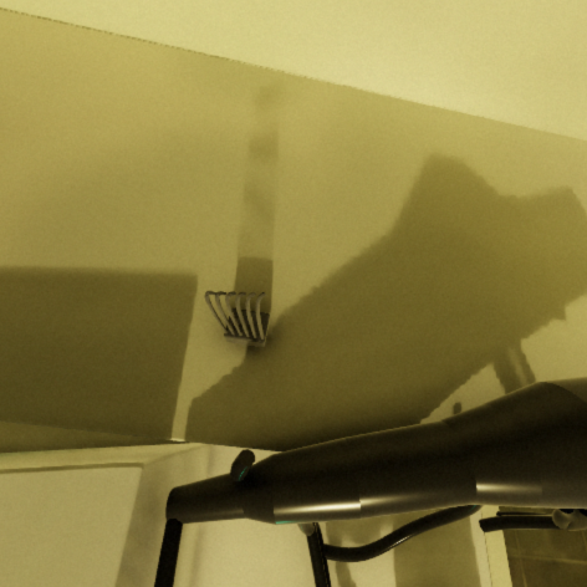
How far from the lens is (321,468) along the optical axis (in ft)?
0.339

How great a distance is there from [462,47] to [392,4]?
66 mm

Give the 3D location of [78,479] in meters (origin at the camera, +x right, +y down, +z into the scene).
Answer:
(-0.063, 0.054, 0.099)

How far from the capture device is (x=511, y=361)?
5.70 inches

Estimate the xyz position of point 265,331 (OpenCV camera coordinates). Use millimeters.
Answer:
(-11, 16, 133)

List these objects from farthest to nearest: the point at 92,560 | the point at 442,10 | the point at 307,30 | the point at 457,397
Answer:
the point at 307,30, the point at 442,10, the point at 457,397, the point at 92,560

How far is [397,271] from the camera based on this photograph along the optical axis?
162mm

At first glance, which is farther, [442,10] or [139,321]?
[442,10]

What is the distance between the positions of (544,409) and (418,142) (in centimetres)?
20.3

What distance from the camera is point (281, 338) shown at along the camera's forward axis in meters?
0.142

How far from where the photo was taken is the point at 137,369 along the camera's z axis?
0.133 meters

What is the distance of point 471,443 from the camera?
98 mm

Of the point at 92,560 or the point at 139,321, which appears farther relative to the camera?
the point at 139,321

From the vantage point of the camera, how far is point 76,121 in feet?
0.622

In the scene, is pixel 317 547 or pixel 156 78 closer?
pixel 317 547

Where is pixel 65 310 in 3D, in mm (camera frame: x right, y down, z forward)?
(-102, 6, 141)

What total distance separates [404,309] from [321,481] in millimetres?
91

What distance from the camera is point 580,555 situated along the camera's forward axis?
1.175 m

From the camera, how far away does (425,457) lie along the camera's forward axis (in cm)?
9.9

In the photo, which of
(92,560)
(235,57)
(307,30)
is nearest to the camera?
(92,560)

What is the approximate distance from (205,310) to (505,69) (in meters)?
0.300

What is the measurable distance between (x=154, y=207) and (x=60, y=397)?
0.327 ft

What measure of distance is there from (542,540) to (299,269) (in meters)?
1.773
